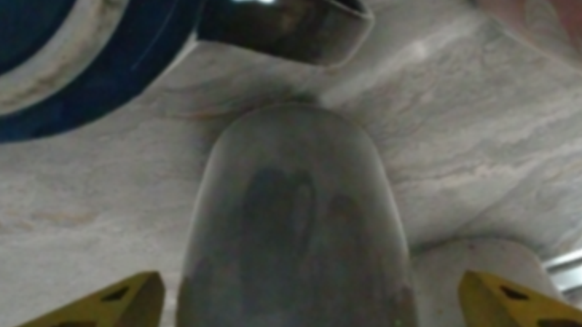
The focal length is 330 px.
(1) Based on this wrist cam shot, is point [581, 165] left of where the TCP is now? Yes or no?
Solution: no
(2) How far in the gripper's pointing direction does point [581, 165] lie beyond the fingertips (millimeters)? Use a full sentence.
Solution: The axial distance from the jaws to point [581, 165] is 58 millimetres.
